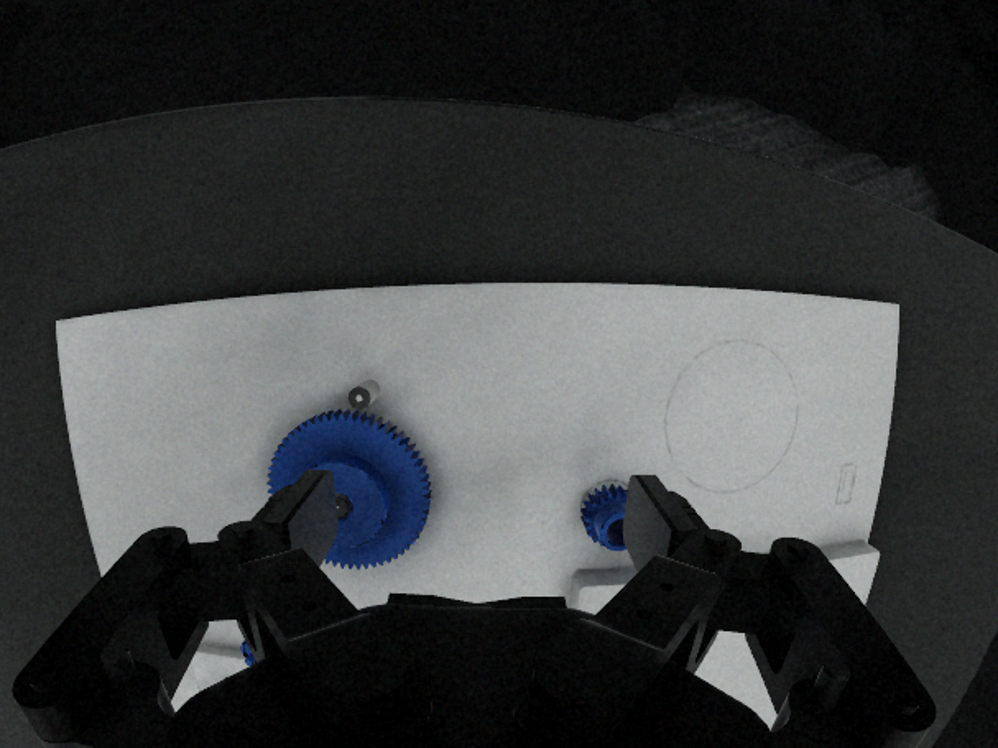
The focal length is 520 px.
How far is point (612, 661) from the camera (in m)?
0.06
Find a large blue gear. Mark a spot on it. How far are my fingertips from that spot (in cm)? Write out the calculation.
Where the fingertips would meet: at (480, 496), depth ~ 15.3 cm
Large blue gear: at (400, 502), depth ~ 18.7 cm
Forward = object depth - fingertip depth = 18.7 - 15.3 = 3.4 cm
Right of the fingertips ~ -2.7 cm
Down from the fingertips ~ 0.8 cm
Total distance = sqrt(forward**2 + right**2 + down**2) = sqrt(3.4**2 + (-2.7)**2 + 0.8**2) = 4.4 cm
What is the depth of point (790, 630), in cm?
9.0
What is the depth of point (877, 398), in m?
0.18
